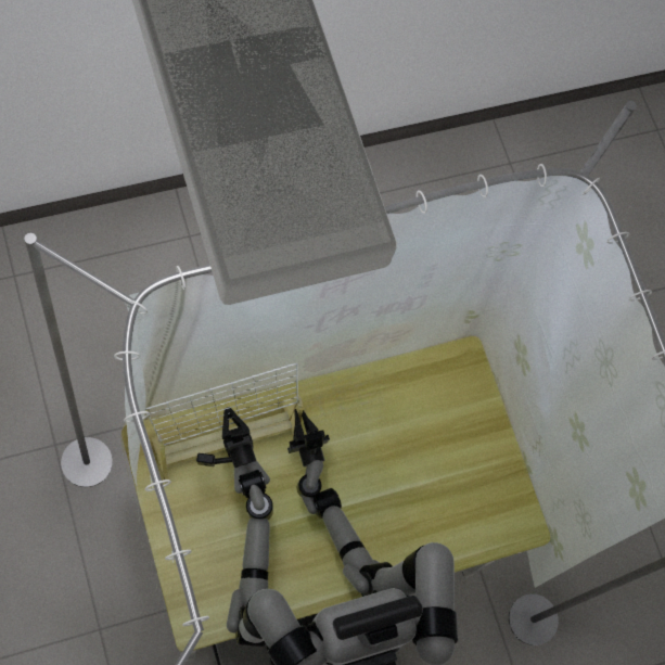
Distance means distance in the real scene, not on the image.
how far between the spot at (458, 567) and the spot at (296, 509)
45 cm
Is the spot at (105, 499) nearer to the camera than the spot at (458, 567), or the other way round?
the spot at (458, 567)
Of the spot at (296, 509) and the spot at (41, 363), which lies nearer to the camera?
the spot at (296, 509)
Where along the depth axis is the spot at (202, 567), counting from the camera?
315 cm
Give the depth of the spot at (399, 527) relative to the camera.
325 cm
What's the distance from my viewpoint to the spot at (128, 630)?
379 cm
